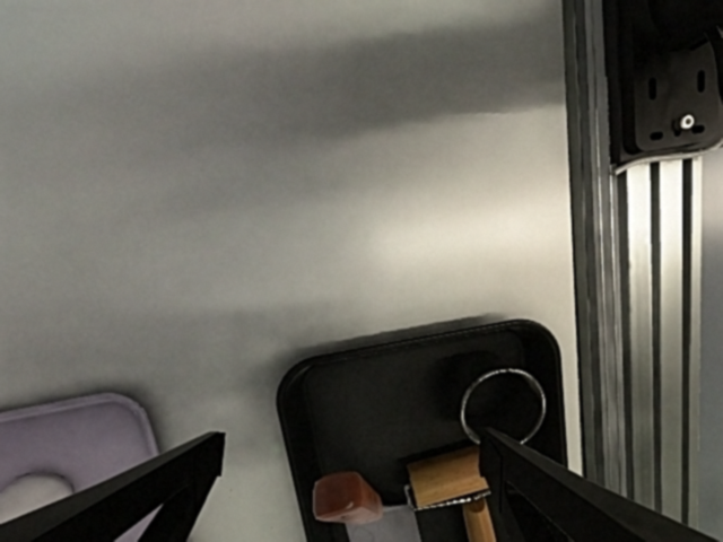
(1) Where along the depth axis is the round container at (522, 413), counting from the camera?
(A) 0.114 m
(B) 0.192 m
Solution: B
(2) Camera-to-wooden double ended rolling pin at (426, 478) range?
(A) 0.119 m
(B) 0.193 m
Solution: B
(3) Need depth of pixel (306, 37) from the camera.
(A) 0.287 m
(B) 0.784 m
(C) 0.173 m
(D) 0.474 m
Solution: C
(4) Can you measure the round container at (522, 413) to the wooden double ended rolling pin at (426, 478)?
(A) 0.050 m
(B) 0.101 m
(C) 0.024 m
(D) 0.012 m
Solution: B
